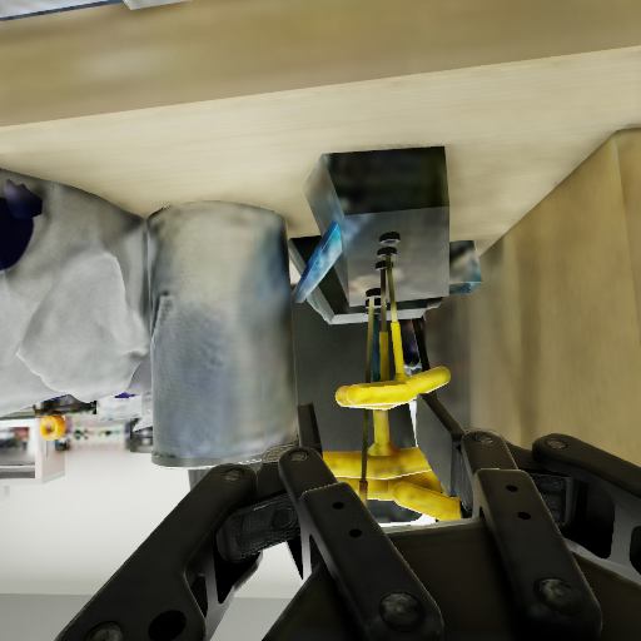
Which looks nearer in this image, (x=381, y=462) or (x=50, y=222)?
(x=50, y=222)

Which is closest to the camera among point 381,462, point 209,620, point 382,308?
point 209,620

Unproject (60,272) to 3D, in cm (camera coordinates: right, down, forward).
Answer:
(-13.8, -2.6, 23.0)

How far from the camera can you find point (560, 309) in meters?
0.264

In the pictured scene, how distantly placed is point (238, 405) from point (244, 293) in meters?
0.065

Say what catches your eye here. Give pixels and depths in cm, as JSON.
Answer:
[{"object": "hex key", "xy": [384, 392], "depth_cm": 23.2}, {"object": "silver metal cylinder", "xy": [235, 306], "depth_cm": 25.2}]

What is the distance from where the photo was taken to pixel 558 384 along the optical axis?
27.2 centimetres

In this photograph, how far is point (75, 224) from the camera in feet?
0.731

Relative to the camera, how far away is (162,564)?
85 mm

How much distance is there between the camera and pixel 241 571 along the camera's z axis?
0.366 ft

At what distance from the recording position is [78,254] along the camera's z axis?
231 millimetres

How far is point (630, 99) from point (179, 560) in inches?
8.80

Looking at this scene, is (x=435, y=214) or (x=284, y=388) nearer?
(x=435, y=214)

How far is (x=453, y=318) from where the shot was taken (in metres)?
0.603

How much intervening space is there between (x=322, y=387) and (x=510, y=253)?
275mm

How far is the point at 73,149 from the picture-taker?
0.188 metres

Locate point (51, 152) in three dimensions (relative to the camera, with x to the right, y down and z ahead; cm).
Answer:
(-11.7, -7.4, 18.9)

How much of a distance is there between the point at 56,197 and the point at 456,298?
47.9 cm
